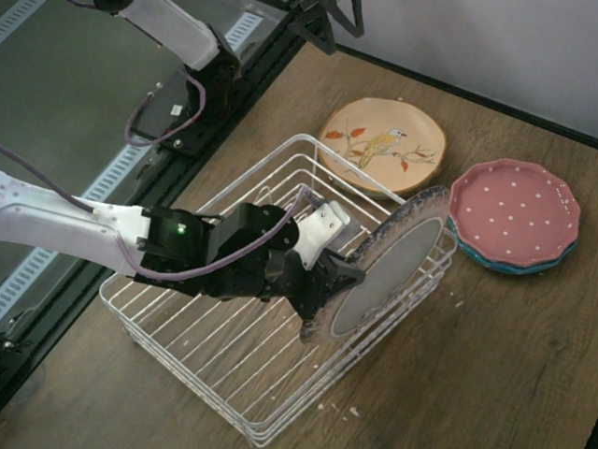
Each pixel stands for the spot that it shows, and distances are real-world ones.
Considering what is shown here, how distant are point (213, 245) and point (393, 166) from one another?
0.597 metres

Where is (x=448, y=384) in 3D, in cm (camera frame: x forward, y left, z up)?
(152.2, -20.4, -21.8)

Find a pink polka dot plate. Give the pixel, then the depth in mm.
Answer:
(526, 199), 1692 mm

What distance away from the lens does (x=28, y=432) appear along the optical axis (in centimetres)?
148.2

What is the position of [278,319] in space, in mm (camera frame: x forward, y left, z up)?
(1592, 29, -135)

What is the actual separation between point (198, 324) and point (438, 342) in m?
0.340

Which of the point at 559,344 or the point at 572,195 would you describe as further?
the point at 572,195

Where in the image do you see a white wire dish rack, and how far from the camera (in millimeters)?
(164, 354), 1427 millimeters

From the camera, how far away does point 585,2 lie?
5.548 ft

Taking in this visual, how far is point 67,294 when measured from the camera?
1.623 metres

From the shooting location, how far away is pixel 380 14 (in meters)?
1.924

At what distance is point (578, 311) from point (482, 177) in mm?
258

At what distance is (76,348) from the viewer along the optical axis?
5.132 feet

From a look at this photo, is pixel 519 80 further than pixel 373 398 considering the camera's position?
Yes

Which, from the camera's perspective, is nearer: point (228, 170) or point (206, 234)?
point (206, 234)

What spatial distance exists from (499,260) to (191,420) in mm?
494

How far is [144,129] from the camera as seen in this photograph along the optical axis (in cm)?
181.0

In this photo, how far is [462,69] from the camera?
6.290 feet

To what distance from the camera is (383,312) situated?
146.1 cm
